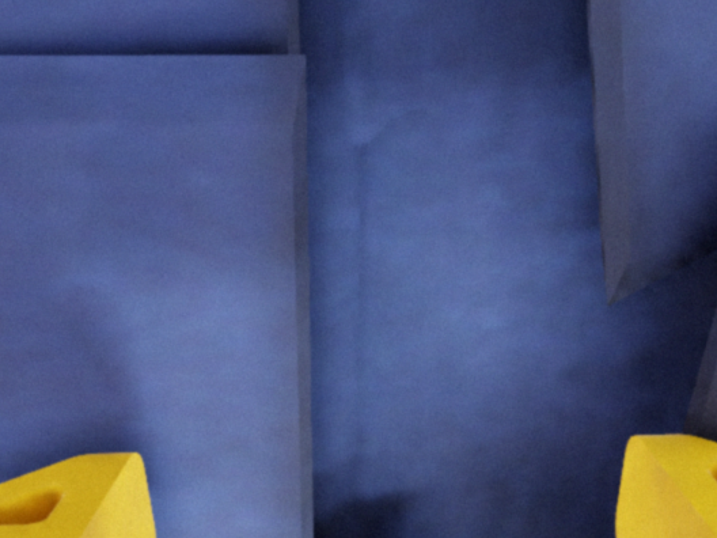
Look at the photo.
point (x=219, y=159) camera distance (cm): 8.9
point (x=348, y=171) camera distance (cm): 10.8
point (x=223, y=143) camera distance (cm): 8.8
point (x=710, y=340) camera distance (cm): 9.2
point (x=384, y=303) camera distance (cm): 11.7
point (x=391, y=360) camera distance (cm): 12.2
